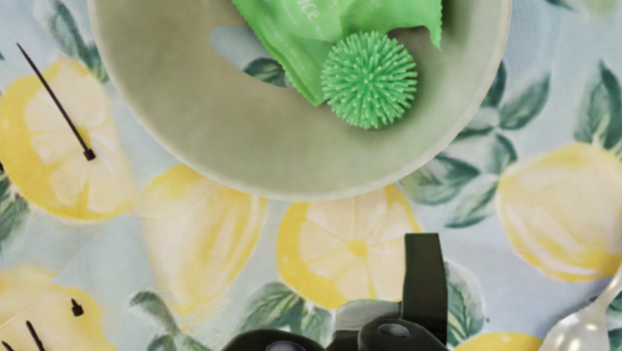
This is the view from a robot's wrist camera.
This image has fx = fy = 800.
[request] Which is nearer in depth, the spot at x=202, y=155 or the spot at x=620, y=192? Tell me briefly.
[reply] The spot at x=202, y=155, I think.
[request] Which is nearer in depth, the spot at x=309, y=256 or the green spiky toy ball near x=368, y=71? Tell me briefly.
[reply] The green spiky toy ball near x=368, y=71, I think.
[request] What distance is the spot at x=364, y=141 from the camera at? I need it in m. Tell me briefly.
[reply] I'd say 0.322 m.
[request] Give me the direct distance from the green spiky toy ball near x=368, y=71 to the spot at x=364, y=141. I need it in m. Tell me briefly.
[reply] About 0.030 m apart.
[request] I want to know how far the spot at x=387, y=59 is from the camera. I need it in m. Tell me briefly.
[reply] I'd estimate 0.302 m.
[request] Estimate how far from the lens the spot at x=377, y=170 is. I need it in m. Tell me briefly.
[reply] Somewhere near 0.303 m.
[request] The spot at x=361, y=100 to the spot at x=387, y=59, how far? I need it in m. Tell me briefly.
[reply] It's about 0.019 m.
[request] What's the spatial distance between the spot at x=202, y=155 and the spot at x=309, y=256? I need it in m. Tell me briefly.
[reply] roughly 0.101 m
